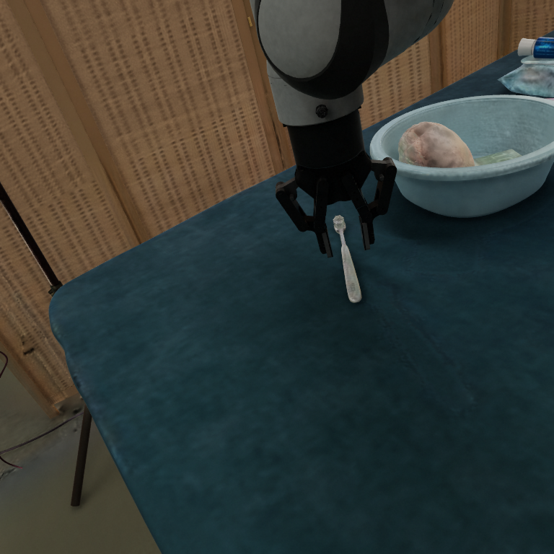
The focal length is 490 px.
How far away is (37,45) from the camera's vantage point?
115.7cm

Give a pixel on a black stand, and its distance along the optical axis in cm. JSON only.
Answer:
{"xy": [55, 283], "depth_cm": 123.0}

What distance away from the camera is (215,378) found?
51.3cm

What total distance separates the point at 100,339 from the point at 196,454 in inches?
9.64

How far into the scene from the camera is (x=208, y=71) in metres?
1.352

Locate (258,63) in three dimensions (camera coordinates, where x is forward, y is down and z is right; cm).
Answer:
(139.9, -60.6, -5.2)

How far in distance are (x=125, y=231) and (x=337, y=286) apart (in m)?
1.012

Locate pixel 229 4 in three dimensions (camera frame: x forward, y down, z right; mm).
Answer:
(1301, -720, -125)

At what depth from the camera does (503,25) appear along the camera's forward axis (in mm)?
1719

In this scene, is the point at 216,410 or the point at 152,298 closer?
the point at 216,410

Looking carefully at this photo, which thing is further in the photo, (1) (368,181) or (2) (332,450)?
(1) (368,181)

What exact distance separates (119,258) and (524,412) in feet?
1.998

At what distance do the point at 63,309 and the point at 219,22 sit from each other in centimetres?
95.9

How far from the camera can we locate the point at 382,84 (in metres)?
1.451

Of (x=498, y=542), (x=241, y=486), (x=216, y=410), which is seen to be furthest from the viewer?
(x=216, y=410)

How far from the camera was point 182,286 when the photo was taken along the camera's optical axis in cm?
67.2

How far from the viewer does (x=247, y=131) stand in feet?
4.842

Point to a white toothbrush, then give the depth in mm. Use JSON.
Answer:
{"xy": [345, 256], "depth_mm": 623}

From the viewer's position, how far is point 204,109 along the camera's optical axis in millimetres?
1393
